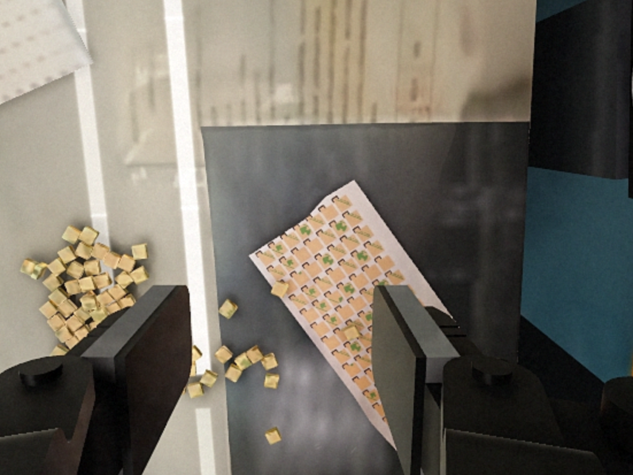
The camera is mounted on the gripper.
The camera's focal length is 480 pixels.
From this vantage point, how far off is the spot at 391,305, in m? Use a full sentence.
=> The camera sees the spot at 391,305 at a depth of 0.091 metres.
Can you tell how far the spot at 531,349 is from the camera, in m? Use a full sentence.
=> From where the picture was taken, the spot at 531,349 is about 0.783 metres away.
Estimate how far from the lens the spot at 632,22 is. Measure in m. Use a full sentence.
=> The spot at 632,22 is at a depth of 0.348 metres.
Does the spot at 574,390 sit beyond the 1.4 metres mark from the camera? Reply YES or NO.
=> NO.
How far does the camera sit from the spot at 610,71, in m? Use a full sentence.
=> Relative to the camera, the spot at 610,71 sits at a depth of 0.363 metres.
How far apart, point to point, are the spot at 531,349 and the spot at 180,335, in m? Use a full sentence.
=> Taking depth into account, the spot at 531,349 and the spot at 180,335 are 0.795 metres apart.
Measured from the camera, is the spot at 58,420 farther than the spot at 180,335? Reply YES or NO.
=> NO.
